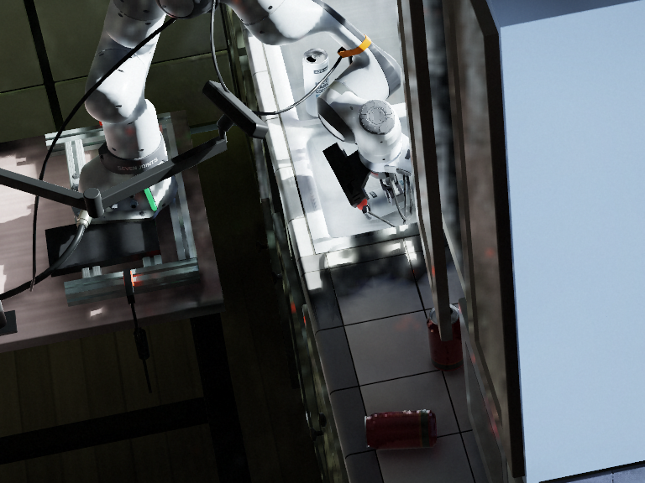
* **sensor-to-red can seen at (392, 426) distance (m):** 3.8
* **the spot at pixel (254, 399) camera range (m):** 5.2
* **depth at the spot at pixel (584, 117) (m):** 2.8
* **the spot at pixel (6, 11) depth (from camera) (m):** 5.4
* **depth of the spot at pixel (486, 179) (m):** 2.9
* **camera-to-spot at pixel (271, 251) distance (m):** 4.8
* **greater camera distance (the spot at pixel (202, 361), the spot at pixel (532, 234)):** spot at pixel (202, 361)
